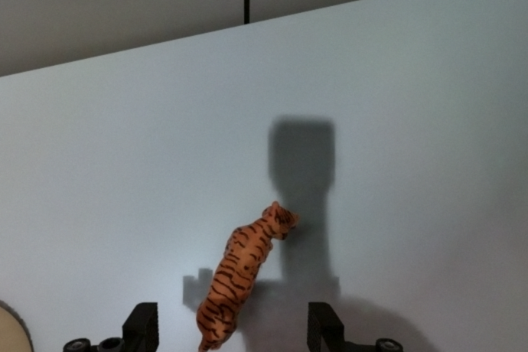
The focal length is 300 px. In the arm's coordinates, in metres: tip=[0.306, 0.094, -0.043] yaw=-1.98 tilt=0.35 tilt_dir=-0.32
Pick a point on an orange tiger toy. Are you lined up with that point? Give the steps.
Orange tiger toy: pixel (252, 242)
Spot straight below the gripper: (236, 310)
Offset right in the picture ≈ 0.009 m
Offset up in the picture ≈ 0.037 m
Picture right, in the arm's axes = (cos(yaw), sin(yaw)) = (cos(-1.98), sin(-1.98)) = (-0.398, -0.917)
Picture up, in the arm's axes = (-sin(yaw), cos(yaw)) = (0.917, -0.398)
Move = offset right × picture right + offset up × picture up = 0.009 × (-0.398, -0.917) + 0.037 × (0.917, -0.398) = (0.030, -0.023) m
New position = tip + move = (0.306, 0.094) + (0.030, -0.023) = (0.336, 0.071) m
Distance to move = √(0.030² + (-0.023)²) = 0.038 m
Lined up (within 0.02 m)? 0.038 ≥ 0.02, so no
